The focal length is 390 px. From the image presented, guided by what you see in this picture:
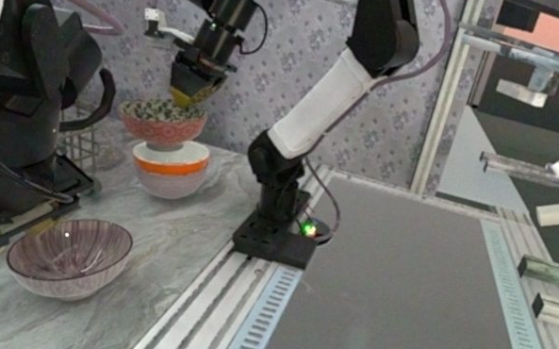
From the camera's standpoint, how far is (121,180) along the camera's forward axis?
787 mm

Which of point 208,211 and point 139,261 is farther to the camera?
point 208,211

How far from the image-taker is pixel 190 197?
76.0 cm

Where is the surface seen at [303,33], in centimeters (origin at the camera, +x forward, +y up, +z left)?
(87.9, 32.0, -6.8)

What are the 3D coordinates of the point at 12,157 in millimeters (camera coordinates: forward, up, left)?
(331, 13, 178)

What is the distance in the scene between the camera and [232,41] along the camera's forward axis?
2.052ft

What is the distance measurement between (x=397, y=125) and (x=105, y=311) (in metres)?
0.654

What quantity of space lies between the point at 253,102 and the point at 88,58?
24.50 inches

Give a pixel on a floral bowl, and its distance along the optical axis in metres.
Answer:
(157, 130), 0.580 metres

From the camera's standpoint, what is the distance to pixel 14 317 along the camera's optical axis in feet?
1.642

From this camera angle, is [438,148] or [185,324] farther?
[438,148]

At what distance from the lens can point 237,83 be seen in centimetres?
98.5

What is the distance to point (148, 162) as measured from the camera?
67.8 cm

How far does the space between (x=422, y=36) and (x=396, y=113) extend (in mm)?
181

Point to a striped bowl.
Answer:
(96, 253)

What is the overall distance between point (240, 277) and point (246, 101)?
20.76 inches

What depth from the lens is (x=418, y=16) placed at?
76.9 cm

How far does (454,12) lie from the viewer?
0.737 meters

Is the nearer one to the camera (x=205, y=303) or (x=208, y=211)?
(x=205, y=303)
